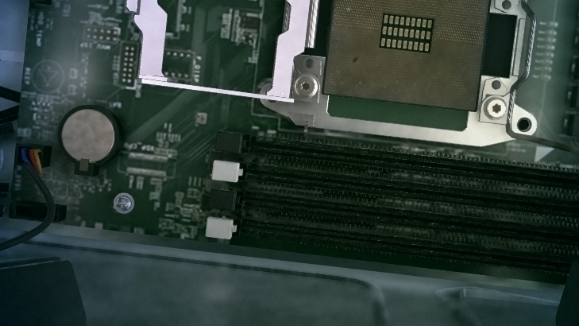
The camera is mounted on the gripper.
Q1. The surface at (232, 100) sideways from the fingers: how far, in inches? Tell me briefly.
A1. 1.2 inches left, roughly.

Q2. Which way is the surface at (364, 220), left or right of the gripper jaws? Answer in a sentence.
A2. For the surface at (364, 220), it's right.

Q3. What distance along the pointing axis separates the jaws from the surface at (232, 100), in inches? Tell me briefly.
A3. Approx. 6.6 inches.

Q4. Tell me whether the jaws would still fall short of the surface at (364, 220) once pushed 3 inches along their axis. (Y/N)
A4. Y.

